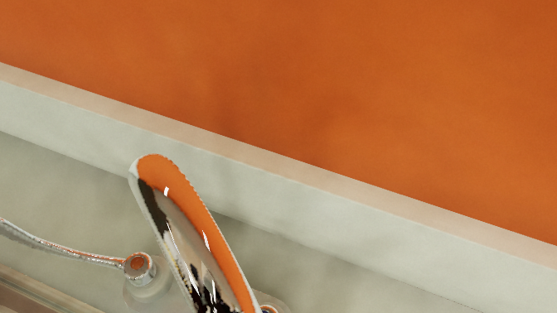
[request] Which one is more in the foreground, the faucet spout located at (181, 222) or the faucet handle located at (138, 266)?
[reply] the faucet spout
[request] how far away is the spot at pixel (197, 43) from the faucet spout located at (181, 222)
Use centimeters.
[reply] 15.8 cm
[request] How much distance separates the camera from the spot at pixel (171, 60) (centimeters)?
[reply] 25.9 cm
